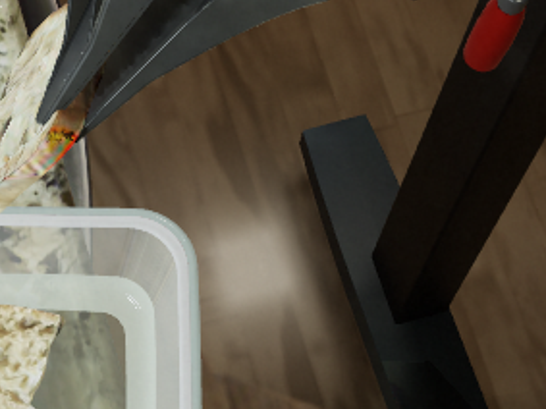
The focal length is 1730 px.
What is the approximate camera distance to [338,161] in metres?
1.749

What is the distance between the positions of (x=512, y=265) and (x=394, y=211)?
0.282 m

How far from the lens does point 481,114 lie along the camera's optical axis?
4.268ft

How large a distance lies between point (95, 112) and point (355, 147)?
47.61 inches

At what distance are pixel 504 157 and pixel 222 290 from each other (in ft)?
1.664

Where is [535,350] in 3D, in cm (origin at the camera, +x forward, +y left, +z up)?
(179.5, -27.0, -15.0)

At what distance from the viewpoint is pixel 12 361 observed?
766mm

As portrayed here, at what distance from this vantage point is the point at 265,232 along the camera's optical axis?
1807 millimetres

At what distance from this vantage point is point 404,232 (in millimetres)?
1577

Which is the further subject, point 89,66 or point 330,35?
point 330,35

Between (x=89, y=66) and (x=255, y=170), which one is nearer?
(x=89, y=66)

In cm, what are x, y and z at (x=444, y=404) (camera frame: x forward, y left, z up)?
(165.9, -16.3, -19.0)

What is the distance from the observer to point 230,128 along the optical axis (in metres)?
1.847

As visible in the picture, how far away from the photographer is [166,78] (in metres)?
1.861

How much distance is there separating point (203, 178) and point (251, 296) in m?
0.139

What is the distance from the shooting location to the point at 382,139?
186.4 cm

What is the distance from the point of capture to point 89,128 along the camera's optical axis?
0.561m

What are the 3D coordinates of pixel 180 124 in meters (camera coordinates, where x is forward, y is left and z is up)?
(1.842, 0.099, 0.085)

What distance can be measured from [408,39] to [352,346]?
36.3cm

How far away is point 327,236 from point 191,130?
0.200 meters
